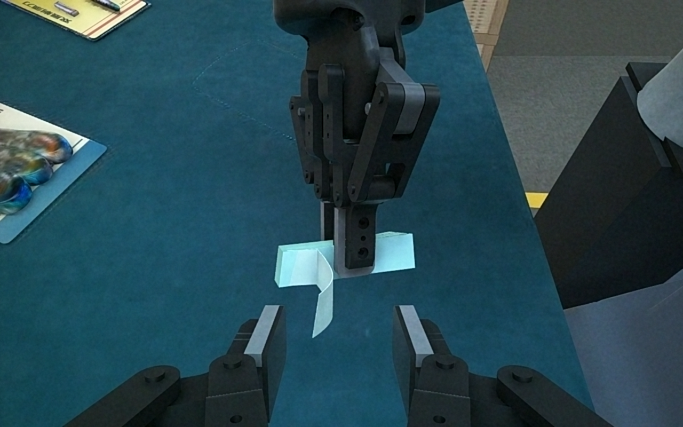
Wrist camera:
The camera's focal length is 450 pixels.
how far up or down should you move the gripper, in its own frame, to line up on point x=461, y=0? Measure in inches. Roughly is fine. up 6 in
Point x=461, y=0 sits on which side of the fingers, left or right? right
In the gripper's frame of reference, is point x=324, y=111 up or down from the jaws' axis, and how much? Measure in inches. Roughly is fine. up 3 in
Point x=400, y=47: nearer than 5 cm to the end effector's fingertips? no
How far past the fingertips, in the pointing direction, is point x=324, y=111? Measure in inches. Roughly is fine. 3 in
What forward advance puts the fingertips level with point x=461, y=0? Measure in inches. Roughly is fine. 5 in
